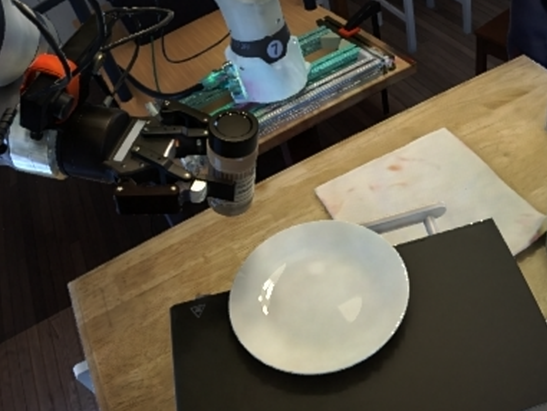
| the white plate @ (313, 325) depth (from camera) | 48.2 centimeters |
| distance camera to the container @ (226, 165) | 45.5 centimeters |
| the container @ (226, 165)–the white plate @ (313, 325) distance | 16.8 centimeters |
